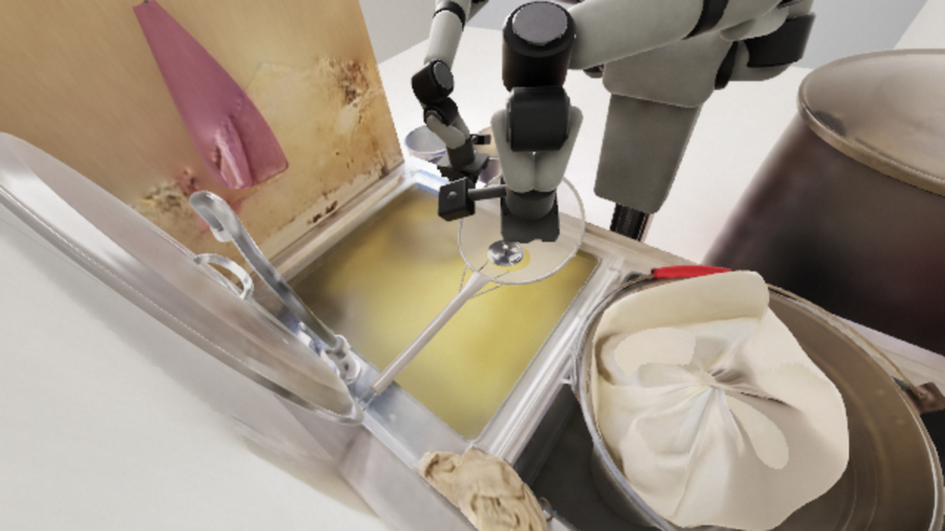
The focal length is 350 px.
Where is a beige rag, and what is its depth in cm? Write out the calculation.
Pixel: (492, 497)
Edge pixels: (464, 514), (510, 465)
Size in pixels = sqrt((510 - 464)^2 + (514 - 465)^2) = 67 px
Actual size: about 7.6 cm
Distance from the camera = focal length * actual size / size in pixels = 350 * 7.6 / 67 = 39.7 cm
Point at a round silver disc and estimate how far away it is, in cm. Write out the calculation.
Pixel: (496, 254)
Edge pixels: (487, 253), (524, 253)
Size in pixels = 524 - 487 = 37 px
Actual size: about 7.4 cm
Distance from the camera = focal length * actual size / size in pixels = 350 * 7.4 / 37 = 70.0 cm
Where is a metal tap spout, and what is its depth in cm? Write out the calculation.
Pixel: (219, 213)
Edge pixels: (198, 191), (316, 336)
Size in pixels = sqrt((316 - 198)^2 + (336 - 191)^2) = 187 px
Actual size: about 21.7 cm
Distance from the camera = focal length * actual size / size in pixels = 350 * 21.7 / 187 = 40.6 cm
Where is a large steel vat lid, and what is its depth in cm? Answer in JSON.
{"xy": [104, 251], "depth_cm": 22.3}
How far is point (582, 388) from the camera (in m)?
0.393
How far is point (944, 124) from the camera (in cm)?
46.5
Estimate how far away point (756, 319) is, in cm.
35.5
